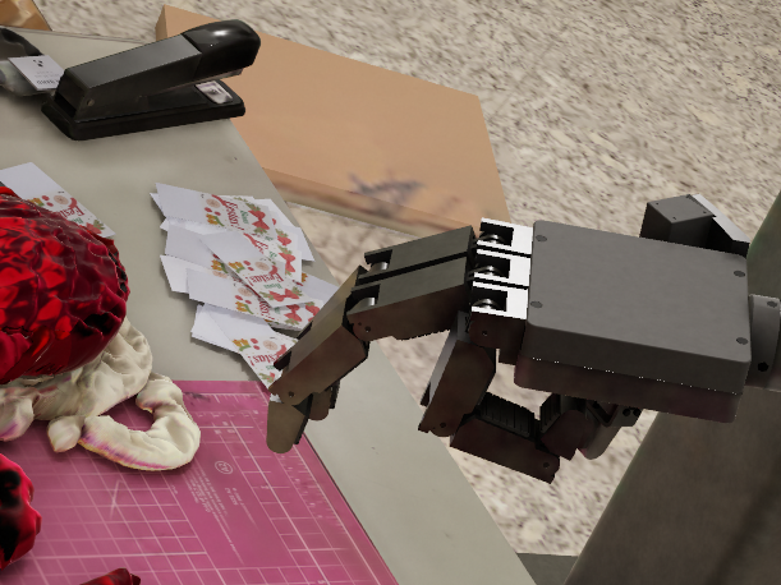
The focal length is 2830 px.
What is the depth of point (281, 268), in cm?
172.4
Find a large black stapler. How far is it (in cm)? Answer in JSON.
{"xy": [141, 90], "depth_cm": 177.5}
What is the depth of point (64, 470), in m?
1.491
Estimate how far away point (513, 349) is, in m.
1.262
